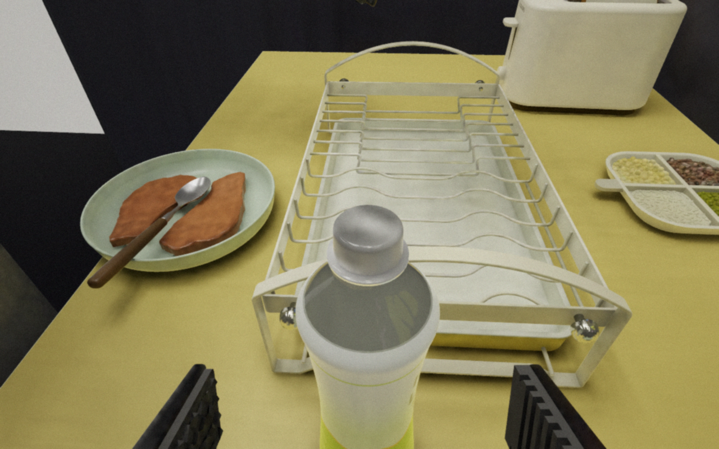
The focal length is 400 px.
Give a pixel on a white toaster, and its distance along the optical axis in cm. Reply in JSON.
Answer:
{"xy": [623, 65], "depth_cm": 60.3}

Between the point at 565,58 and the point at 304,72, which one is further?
the point at 304,72

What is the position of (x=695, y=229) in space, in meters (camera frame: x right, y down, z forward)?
(0.353, 0.006, 0.421)

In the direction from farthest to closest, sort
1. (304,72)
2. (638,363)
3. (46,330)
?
(304,72)
(46,330)
(638,363)

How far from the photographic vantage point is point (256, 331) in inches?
13.78

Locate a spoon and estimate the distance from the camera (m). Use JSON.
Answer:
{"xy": [124, 256], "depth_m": 0.360}

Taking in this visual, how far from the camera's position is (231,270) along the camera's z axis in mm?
405

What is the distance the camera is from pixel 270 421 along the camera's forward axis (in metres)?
0.291

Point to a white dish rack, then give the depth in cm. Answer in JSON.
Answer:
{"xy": [615, 313], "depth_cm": 26.4}

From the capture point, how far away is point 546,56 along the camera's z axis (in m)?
0.608

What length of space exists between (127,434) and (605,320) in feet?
1.126

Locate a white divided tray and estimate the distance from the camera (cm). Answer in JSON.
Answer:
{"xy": [672, 190], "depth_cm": 47.7}

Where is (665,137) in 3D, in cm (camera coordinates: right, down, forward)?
(46.2, -13.2, 60.3)

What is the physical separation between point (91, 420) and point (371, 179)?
1.193ft

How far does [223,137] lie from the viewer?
0.614 m

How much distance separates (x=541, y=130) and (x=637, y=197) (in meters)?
0.200

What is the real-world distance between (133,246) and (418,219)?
0.266 meters

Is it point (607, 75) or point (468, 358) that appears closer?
point (468, 358)

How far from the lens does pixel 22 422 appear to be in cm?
29.3

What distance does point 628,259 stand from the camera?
0.412 meters

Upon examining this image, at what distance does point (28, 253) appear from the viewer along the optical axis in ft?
4.865
